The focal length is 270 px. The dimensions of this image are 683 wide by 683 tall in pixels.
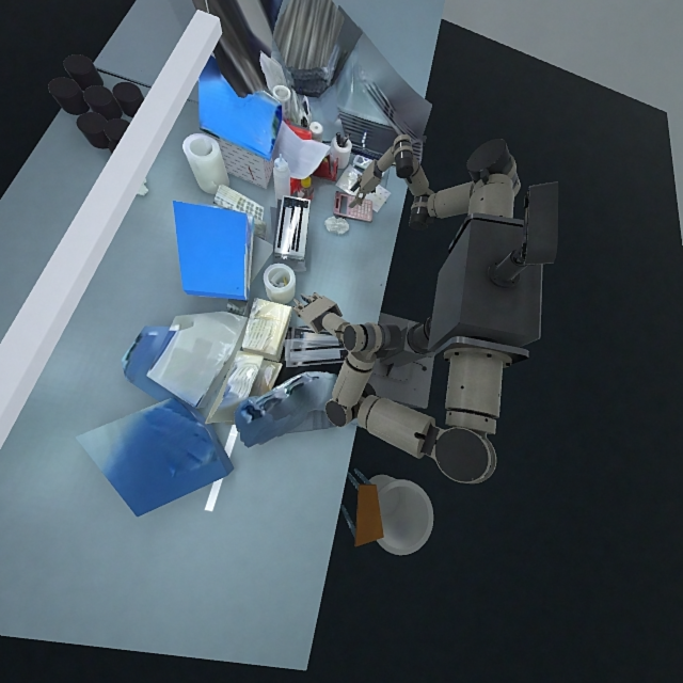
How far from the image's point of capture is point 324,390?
906 millimetres

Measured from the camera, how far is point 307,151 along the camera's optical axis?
1168 mm

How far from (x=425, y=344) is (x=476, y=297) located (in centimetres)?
49.2

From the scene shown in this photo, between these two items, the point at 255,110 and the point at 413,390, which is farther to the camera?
the point at 413,390

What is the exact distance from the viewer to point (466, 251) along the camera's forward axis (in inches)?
26.48

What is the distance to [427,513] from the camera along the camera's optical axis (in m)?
1.41

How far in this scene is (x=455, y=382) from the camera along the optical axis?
660 millimetres

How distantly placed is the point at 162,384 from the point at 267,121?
3.384ft

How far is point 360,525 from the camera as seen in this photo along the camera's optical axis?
1.25 meters

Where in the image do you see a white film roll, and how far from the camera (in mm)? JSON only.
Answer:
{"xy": [276, 296], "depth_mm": 1000}

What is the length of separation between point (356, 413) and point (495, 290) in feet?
1.48

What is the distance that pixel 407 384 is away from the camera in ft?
5.17

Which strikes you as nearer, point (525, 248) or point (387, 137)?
point (525, 248)

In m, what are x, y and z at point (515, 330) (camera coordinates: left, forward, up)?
(-0.388, 0.609, 0.025)

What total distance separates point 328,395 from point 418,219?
2.543 ft

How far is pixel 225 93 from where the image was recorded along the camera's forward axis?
40.92 inches

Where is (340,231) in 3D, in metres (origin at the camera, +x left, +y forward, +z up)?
(0.002, 1.184, 0.478)

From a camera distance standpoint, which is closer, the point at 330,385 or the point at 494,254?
the point at 494,254
